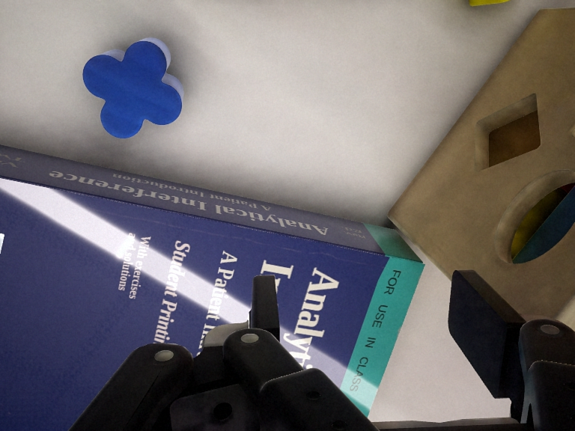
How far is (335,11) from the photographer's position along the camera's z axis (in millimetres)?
267

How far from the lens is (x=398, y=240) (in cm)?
29.7

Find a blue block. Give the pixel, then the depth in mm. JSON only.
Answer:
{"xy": [144, 96], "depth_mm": 228}

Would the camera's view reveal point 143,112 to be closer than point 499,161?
Yes

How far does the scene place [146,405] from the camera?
0.096 metres

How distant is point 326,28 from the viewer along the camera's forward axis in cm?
27.0

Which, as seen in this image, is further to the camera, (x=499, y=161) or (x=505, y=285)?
(x=499, y=161)

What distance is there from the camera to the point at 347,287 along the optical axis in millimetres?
273

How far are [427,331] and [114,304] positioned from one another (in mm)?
199

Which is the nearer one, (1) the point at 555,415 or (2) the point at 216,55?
(1) the point at 555,415

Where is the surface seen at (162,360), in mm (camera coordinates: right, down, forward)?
(-26, 30, 110)

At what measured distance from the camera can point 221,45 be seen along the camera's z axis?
0.264 meters

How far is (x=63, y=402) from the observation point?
10.60 inches

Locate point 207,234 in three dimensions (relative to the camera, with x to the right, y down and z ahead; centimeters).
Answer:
(-3.8, 0.9, 25.1)

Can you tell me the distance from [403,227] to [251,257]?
0.087m

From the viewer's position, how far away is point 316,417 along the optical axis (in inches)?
3.35

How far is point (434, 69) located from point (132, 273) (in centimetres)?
19.0

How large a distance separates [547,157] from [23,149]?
0.805 ft
